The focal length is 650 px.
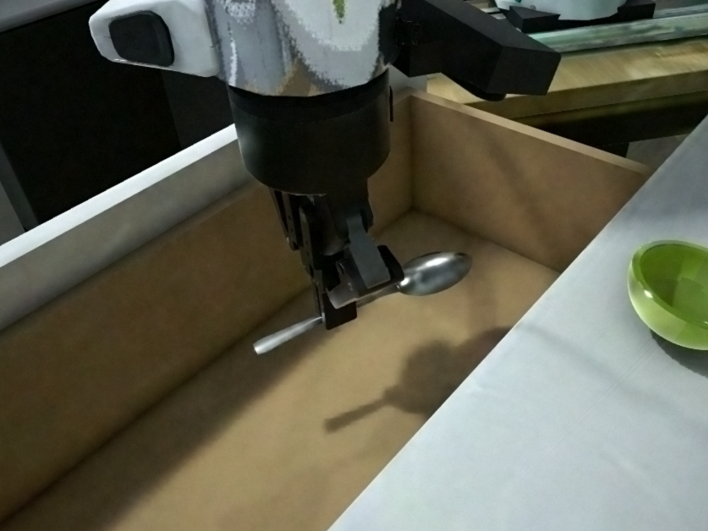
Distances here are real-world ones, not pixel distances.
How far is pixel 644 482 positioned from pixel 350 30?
0.183 m

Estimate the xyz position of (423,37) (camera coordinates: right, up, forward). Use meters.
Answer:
(0.031, 0.101, 0.287)

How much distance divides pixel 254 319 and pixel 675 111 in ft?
1.922

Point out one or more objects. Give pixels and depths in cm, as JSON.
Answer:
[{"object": "metal spoon", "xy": [440, 273], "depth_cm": 43.0}]

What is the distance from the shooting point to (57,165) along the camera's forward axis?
147.5 cm

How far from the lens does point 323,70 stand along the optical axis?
25.3 centimetres

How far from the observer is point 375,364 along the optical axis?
47.9cm

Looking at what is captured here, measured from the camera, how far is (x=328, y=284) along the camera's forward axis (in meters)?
0.375

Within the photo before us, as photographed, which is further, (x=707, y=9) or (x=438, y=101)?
(x=707, y=9)

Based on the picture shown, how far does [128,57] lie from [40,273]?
0.149 m

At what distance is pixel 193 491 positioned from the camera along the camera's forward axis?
41.4 cm

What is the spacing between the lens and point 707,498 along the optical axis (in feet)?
0.545

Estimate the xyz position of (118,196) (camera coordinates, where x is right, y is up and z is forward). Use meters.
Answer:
(-0.140, 0.041, 0.394)

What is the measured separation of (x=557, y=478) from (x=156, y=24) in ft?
0.734

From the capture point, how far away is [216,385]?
475 mm

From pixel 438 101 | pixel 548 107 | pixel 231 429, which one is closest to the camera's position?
pixel 231 429

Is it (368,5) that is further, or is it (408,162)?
(408,162)

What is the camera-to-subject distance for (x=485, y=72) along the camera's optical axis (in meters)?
0.279
